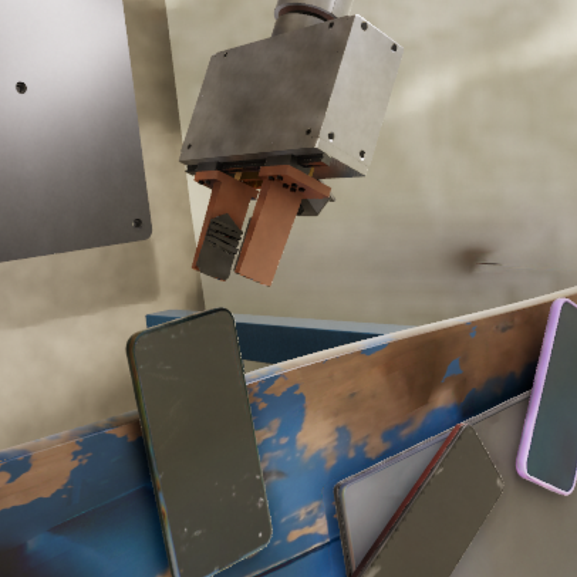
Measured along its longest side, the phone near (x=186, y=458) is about 16.5 cm.
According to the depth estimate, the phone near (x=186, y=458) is 50.3 cm from the camera.
